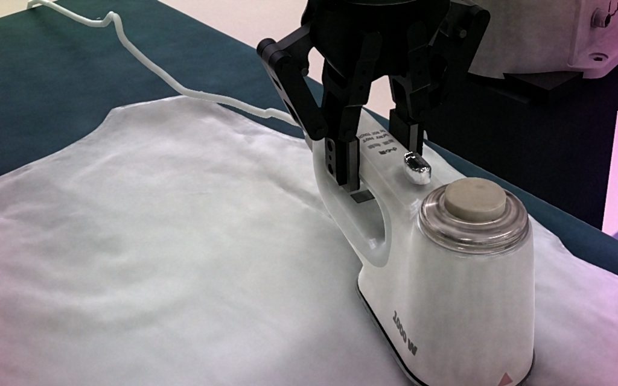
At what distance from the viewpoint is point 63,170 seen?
2.274 ft

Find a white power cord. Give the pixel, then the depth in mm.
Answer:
(134,52), 761 mm

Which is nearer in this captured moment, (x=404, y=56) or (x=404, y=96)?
(x=404, y=56)

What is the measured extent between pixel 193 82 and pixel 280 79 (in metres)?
0.37

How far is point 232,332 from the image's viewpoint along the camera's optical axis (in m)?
0.52

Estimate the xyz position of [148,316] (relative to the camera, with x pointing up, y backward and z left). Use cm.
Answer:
(-7.5, -53.8, 9.7)

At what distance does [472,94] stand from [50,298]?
1.341 ft

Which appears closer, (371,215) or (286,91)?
(286,91)

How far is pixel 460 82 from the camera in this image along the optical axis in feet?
1.68

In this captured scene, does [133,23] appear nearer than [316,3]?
No

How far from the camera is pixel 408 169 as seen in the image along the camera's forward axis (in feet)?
1.58

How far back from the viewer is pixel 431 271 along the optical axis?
0.43 meters

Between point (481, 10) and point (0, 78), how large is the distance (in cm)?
53.2

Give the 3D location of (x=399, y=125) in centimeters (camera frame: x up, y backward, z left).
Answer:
(4.0, -52.3, -5.4)

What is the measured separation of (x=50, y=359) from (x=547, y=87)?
1.462ft

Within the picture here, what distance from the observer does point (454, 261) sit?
424 millimetres

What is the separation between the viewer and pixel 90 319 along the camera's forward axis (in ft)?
1.76

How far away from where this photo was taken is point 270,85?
795 mm
